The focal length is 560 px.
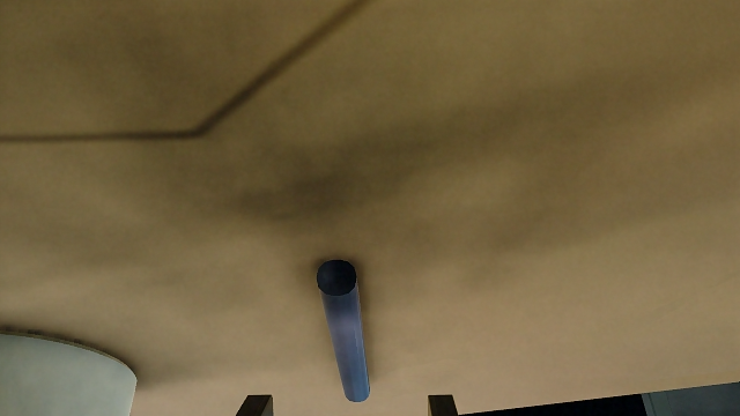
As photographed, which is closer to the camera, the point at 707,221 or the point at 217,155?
the point at 217,155

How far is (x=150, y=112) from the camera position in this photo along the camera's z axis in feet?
0.36

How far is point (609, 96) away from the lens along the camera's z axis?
108 millimetres

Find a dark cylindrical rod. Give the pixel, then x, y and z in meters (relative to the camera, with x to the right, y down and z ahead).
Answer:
(337,294), at (-0.009, 0.024, 0.156)

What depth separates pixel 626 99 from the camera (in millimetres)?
109

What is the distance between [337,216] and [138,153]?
0.05 m

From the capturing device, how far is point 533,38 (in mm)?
97

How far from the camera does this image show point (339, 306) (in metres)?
0.16

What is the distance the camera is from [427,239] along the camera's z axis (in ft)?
0.49

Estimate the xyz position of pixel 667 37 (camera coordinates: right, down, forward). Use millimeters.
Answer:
(51, -29, 97)

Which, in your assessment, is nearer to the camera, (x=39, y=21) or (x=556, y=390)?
(x=39, y=21)

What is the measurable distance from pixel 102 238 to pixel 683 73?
0.459ft

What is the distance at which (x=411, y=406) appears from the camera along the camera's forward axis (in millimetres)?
283

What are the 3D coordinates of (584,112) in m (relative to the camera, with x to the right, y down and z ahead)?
(0.043, -0.019, 0.112)

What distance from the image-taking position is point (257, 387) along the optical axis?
255mm

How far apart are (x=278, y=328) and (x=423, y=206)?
88 millimetres

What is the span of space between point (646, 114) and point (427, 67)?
47 millimetres

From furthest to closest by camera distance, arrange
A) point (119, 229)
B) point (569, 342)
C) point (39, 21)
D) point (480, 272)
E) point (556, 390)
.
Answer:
point (556, 390) → point (569, 342) → point (480, 272) → point (119, 229) → point (39, 21)
